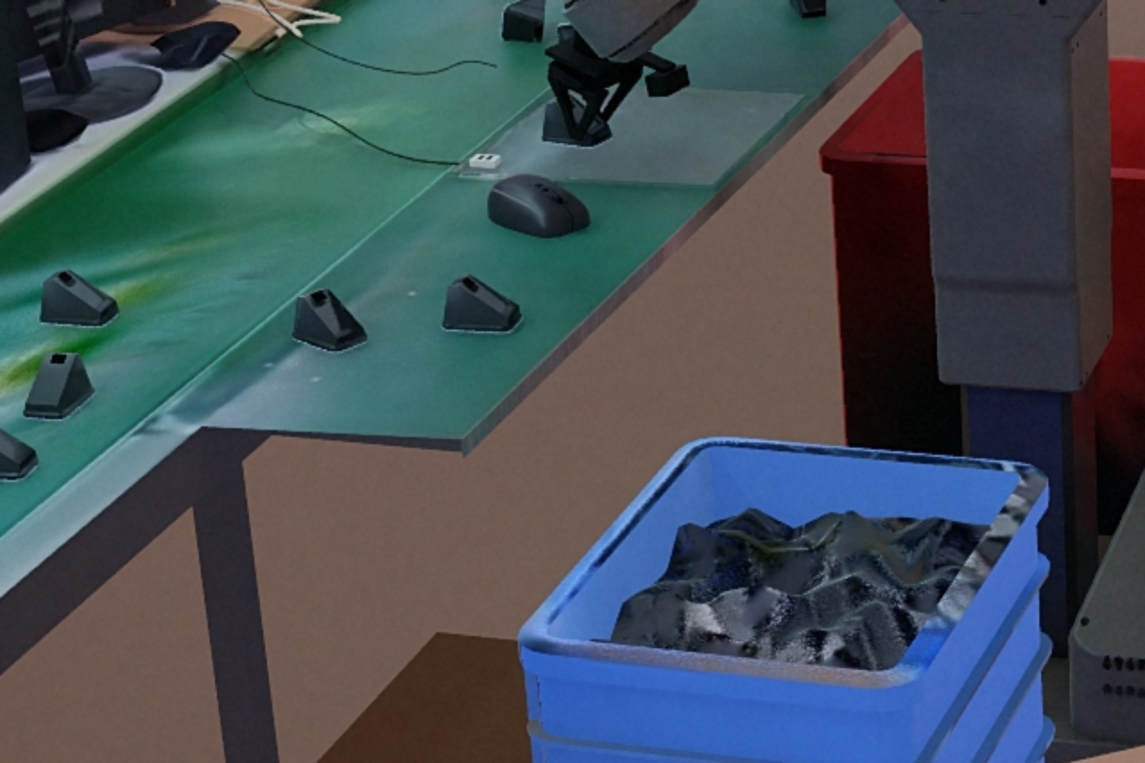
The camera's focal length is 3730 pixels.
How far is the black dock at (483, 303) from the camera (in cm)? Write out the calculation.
True size ~ 6.9 cm
Edge pixels: (446, 301), (519, 306)
Size in the image = sqrt((519 - 446)**2 + (306 - 301)**2) = 73 px
Distance = focal length * true size / size in the image = 3730 * 6.9 / 73 = 352.6 cm
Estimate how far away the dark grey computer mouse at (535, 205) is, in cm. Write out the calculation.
True size ~ 11.3 cm
Edge pixels: (489, 192), (591, 222)
Size in the image = sqrt((591 - 489)**2 + (222 - 192)**2) = 106 px
Distance = focal length * true size / size in the image = 3730 * 11.3 / 106 = 397.6 cm
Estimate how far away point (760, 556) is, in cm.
332.6
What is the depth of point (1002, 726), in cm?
322.2
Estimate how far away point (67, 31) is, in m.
4.13
